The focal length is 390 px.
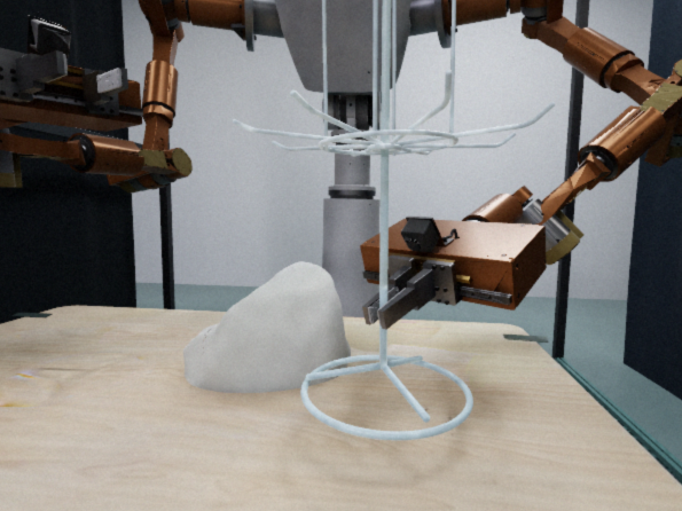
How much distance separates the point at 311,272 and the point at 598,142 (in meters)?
0.400

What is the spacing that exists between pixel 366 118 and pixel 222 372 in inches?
32.72

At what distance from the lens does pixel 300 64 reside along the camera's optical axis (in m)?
0.945

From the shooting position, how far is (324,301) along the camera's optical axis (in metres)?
0.436

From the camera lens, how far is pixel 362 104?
103.5 centimetres

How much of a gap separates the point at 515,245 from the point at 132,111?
0.399 metres

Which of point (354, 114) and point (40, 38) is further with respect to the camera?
point (354, 114)

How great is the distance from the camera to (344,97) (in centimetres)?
105.9

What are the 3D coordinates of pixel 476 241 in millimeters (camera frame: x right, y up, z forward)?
(121, 13, 346)

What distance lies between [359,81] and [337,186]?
0.268m

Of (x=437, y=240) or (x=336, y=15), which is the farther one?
(x=336, y=15)

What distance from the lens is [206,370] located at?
404 mm

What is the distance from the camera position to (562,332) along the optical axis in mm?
1818

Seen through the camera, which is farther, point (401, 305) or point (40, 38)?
point (40, 38)

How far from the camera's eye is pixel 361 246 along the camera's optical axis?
1.314ft

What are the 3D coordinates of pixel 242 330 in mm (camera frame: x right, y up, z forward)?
(-98, -75, 404)

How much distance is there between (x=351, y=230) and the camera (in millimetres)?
1054
